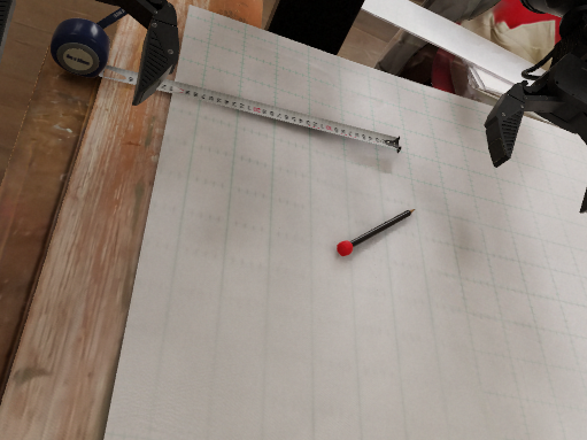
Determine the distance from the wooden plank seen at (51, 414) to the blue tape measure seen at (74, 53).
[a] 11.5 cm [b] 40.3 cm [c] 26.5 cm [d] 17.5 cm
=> b
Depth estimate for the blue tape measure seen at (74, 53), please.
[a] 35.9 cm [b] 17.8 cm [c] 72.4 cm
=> c
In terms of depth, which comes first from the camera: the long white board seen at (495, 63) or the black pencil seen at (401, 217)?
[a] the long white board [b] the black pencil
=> b
